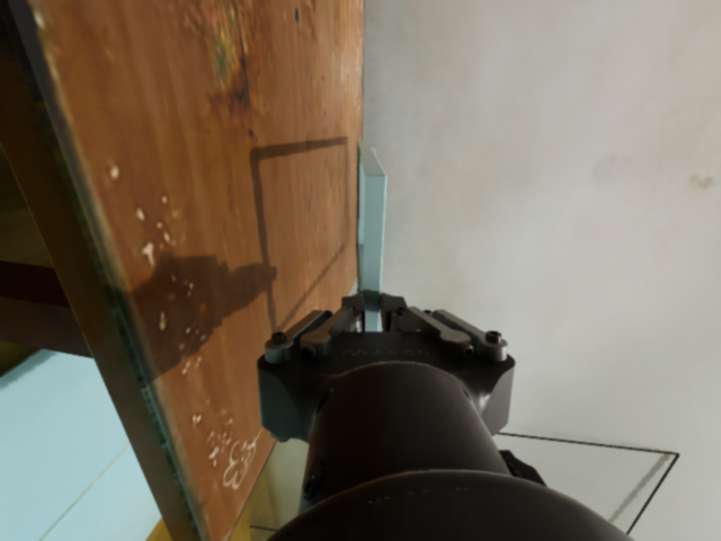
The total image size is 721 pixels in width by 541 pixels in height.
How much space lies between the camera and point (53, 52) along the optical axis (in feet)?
0.307

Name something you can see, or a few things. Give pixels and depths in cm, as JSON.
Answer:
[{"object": "clear framed panel", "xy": [367, 248], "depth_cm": 20.1}]

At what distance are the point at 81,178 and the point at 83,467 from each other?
0.505m

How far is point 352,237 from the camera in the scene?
0.484m

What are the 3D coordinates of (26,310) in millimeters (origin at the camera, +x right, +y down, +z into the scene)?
(-213, 25, 212)

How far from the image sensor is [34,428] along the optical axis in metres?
0.365

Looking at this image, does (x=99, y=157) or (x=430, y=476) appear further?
(x=99, y=157)

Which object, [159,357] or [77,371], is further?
[77,371]

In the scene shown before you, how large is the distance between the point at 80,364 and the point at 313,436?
47.0cm

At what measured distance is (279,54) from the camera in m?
0.219

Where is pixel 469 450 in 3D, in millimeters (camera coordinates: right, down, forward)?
(20, 34, 62)

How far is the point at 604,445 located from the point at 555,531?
0.883 meters

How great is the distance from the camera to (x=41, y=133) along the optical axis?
96 mm

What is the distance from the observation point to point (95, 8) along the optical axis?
0.103 m

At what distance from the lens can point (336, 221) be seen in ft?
1.292

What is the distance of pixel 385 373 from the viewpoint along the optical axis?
8.6cm

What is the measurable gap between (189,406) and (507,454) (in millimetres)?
156

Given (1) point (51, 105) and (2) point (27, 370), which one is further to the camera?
(2) point (27, 370)
